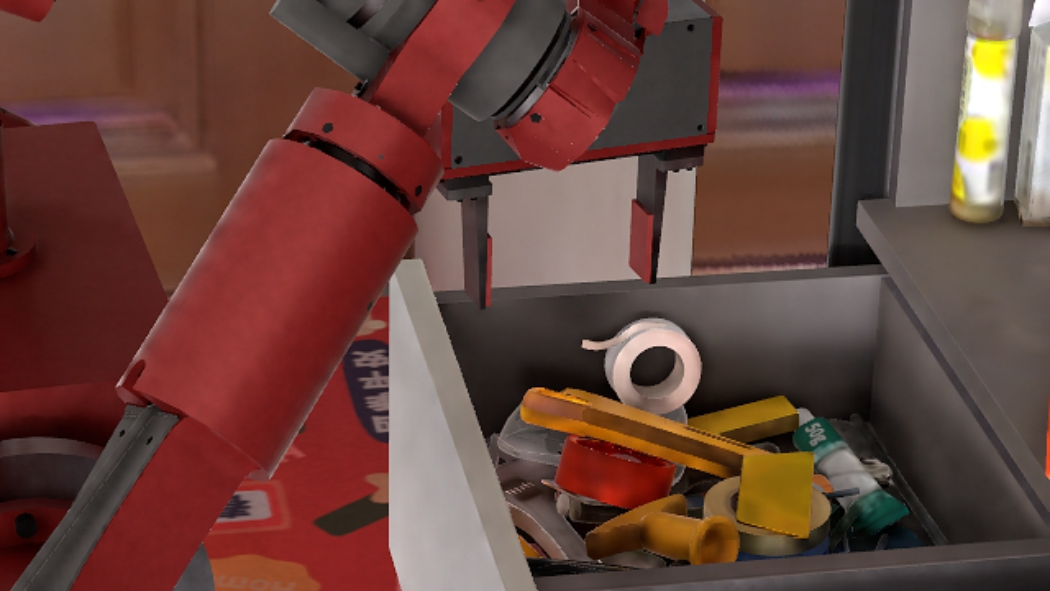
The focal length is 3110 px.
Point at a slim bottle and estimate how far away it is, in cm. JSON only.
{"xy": [999, 61], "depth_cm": 188.7}
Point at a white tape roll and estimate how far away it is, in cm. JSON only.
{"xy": [676, 383], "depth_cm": 192.0}
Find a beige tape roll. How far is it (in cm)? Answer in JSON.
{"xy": [762, 540], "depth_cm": 174.8}
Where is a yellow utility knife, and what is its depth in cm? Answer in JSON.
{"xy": [724, 463], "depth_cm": 184.3}
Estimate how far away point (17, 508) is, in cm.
139.8
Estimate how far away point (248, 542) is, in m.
3.44
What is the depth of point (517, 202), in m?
3.27
